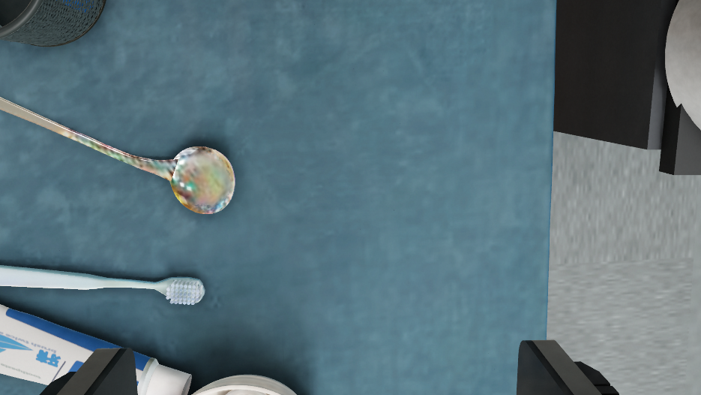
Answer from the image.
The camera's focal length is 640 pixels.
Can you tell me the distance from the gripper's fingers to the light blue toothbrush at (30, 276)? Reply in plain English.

The distance separating the light blue toothbrush at (30, 276) from the fingertips is 364mm.

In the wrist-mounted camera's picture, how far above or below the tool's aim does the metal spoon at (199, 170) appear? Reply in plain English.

Aligning the fingers with the metal spoon at (199, 170), as seen in the wrist camera, takes a vertical move of 6mm up.

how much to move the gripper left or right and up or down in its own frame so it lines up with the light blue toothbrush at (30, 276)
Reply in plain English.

To line the gripper up with the light blue toothbrush at (30, 276) in its own frame, it should move 207mm to the left and 67mm down.

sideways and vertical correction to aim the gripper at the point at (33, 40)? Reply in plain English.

Relative to where the gripper currently aims, the point at (33, 40) lies 177mm to the left and 89mm up.

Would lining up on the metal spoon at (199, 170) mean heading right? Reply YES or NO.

NO

